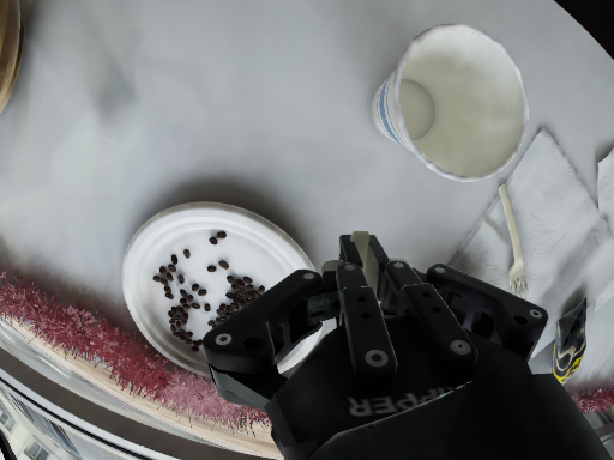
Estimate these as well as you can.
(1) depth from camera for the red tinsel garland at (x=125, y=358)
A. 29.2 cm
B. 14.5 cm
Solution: A
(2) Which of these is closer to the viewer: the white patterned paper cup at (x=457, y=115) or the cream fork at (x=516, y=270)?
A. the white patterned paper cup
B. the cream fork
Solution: A
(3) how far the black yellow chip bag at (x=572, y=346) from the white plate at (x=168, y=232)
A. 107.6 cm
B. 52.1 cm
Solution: B
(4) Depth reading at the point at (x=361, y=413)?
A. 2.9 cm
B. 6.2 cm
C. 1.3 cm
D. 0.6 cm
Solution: B
